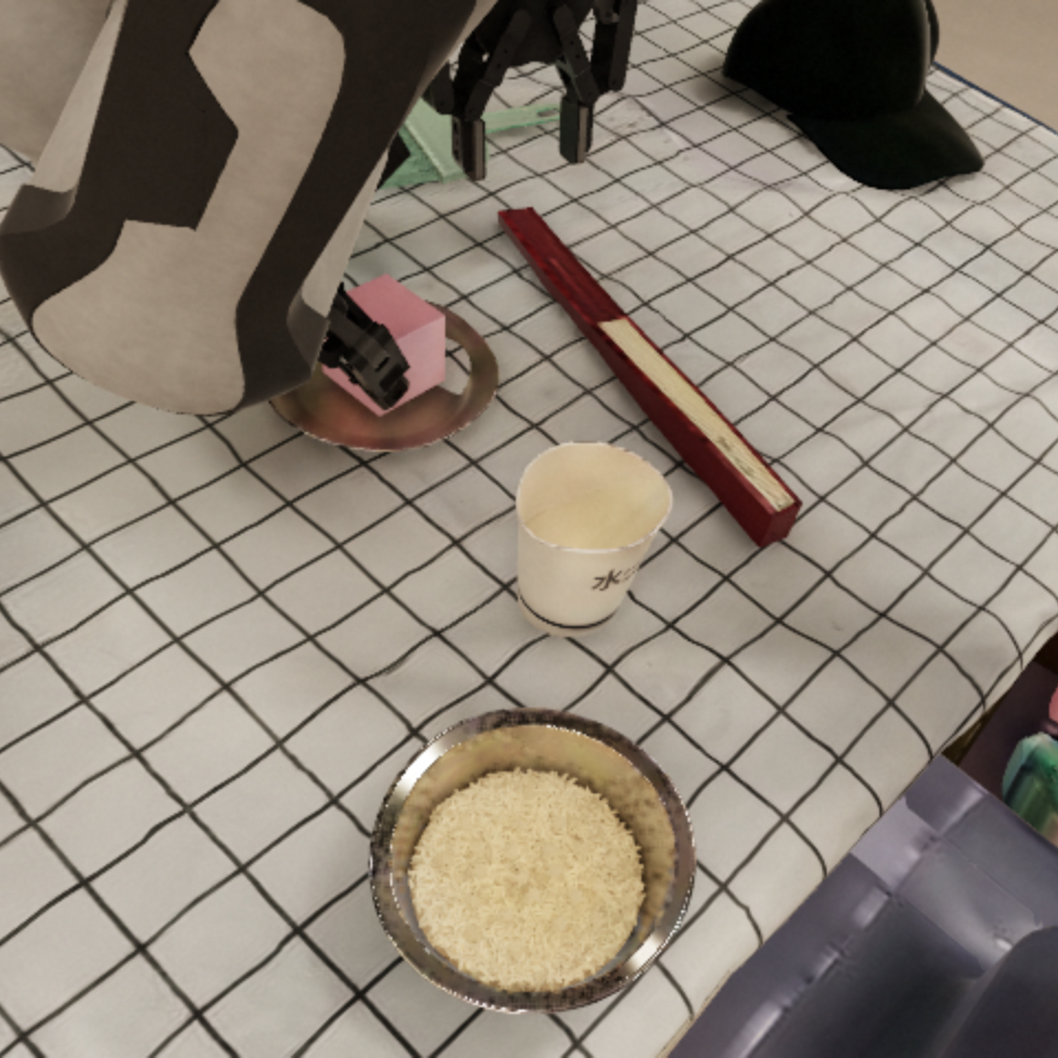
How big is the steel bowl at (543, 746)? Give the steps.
Real size ~ 13.3 cm
Edge pixels: (368, 860), (695, 860)
Size in pixels = 695 - 368 = 327 px
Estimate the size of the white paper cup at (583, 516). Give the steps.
Real size ~ 10.2 cm
Edge pixels: (527, 621), (621, 447)
Size in pixels = sqrt((621 - 527)**2 + (621 - 447)**2) = 198 px
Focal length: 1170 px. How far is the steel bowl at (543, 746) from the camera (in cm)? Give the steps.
Distance from the camera = focal length * real size / size in pixels = 1170 * 13.3 / 327 = 47.6 cm
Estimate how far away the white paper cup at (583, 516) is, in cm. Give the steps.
Distance from the camera = focal length * real size / size in pixels = 1170 * 10.2 / 198 = 60.3 cm
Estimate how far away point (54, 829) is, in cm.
49.1
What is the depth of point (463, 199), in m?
0.84
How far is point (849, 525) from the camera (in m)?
0.70
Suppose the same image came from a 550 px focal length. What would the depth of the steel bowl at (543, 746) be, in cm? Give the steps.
Distance from the camera = focal length * real size / size in pixels = 550 * 13.3 / 327 = 22.4 cm
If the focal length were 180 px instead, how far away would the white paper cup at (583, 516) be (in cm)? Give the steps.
Distance from the camera = focal length * real size / size in pixels = 180 * 10.2 / 198 = 9.3 cm
